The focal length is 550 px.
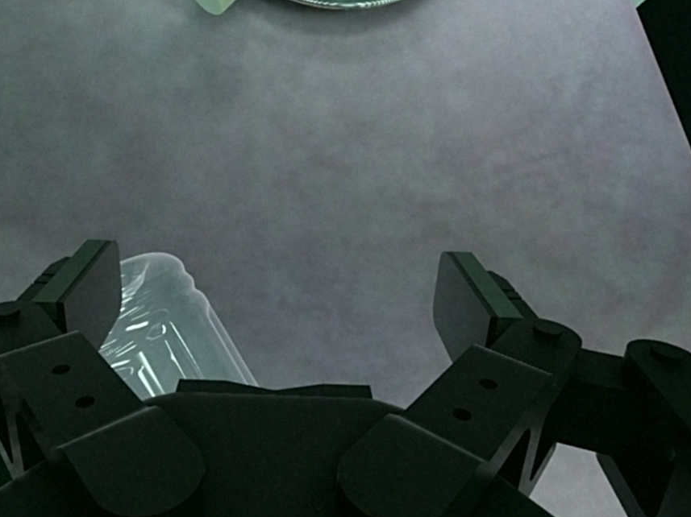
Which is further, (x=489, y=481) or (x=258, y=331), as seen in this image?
(x=258, y=331)

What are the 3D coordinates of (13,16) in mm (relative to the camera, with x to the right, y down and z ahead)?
(-155, -113, 236)

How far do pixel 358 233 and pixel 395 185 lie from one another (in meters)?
0.03

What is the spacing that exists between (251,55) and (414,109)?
81 mm

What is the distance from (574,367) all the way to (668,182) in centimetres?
21.2

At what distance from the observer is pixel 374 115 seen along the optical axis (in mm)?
259

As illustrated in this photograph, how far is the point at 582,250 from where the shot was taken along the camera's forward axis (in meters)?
0.27

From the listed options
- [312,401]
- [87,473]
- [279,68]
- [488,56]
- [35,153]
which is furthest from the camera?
[488,56]

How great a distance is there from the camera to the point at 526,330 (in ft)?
0.36

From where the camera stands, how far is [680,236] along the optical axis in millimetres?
275

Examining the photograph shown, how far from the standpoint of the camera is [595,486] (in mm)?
247

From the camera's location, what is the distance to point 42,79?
0.766 ft

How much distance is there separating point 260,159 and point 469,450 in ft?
0.64

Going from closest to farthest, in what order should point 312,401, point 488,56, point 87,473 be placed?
point 87,473 < point 312,401 < point 488,56

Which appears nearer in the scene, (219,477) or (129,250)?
(219,477)

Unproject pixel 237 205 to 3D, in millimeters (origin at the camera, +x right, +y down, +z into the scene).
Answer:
(-48, -24, 240)

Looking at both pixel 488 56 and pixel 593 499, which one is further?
pixel 488 56

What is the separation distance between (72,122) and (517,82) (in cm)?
21.0

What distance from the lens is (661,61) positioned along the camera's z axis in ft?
1.90

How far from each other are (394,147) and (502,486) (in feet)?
0.66

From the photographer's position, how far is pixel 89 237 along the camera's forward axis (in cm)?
22.6

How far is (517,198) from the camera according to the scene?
10.40 inches

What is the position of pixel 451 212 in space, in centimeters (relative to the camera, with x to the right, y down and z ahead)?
(4.7, -2.2, 25.7)
